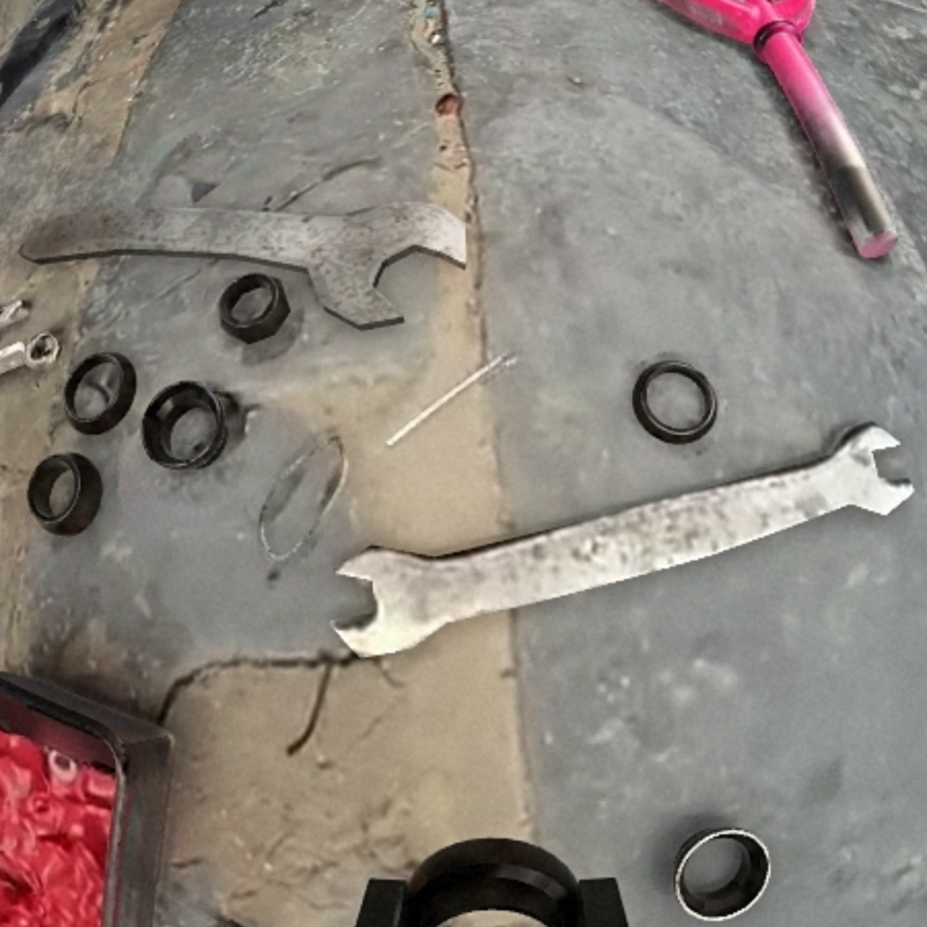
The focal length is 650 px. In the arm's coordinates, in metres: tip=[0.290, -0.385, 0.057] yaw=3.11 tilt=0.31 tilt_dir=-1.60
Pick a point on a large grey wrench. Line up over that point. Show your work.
Large grey wrench: pixel (347, 275)
Going straight down, the gripper lands at: (493, 798)
Offset right in the picture ≈ -0.066 m
Offset up in the picture ≈ 0.217 m
Picture right, in the arm's axes = (cos(yaw), sin(yaw)) = (cos(3.11), sin(3.11)) = (-1.000, 0.032)
Picture up, in the arm's axes = (-sin(yaw), cos(yaw)) = (-0.032, -1.000)
Move = offset right × picture right + offset up × picture up = -0.066 × (-1.000, 0.032) + 0.217 × (-0.032, -1.000) = (0.059, -0.219) m
New position = tip + move = (0.290, -0.385) + (0.059, -0.219) = (0.349, -0.604) m
Length of the move = √(0.059² + (-0.219)²) = 0.227 m
Lined up already (within 0.02 m)? 0.227 ≥ 0.02, so no
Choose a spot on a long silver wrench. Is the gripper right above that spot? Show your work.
Long silver wrench: pixel (458, 594)
Going straight down, the gripper lands at: (493, 798)
Offset right in the picture ≈ -0.013 m
Offset up in the picture ≈ 0.079 m
Picture right, in the arm's axes = (cos(yaw), sin(yaw)) = (cos(3.11), sin(3.11)) = (-1.000, 0.032)
Picture up, in the arm's axes = (-sin(yaw), cos(yaw)) = (-0.032, -1.000)
Move = offset right × picture right + offset up × picture up = -0.013 × (-1.000, 0.032) + 0.079 × (-0.032, -1.000) = (0.010, -0.079) m
New position = tip + move = (0.290, -0.385) + (0.010, -0.079) = (0.300, -0.464) m
Length of the move = √(0.010² + (-0.079)²) = 0.080 m
Lined up (within 0.02 m)? 0.080 ≥ 0.02, so no
